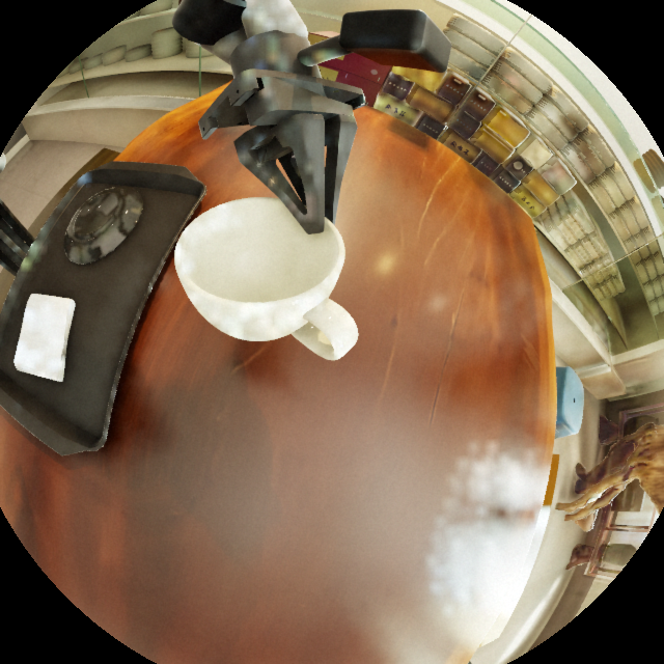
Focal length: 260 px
<question>Checking: how far is the white napkin @ (49, 360) from my camera right now (millimeters)? Return JSON.</question>
<answer>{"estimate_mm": 184}</answer>
<question>Of the black saucer @ (109, 220) and the black tray @ (50, 412), which lies nearer to the camera? Return JSON.</question>
<answer>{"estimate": "black tray"}</answer>
<question>Distance of point (552, 443) from the lens (millimeters)? Return JSON.</question>
<answer>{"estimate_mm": 402}</answer>
<question>The white cup @ (255, 252) is how far from the camera (millimeters)? Return JSON.</question>
<answer>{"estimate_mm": 192}</answer>
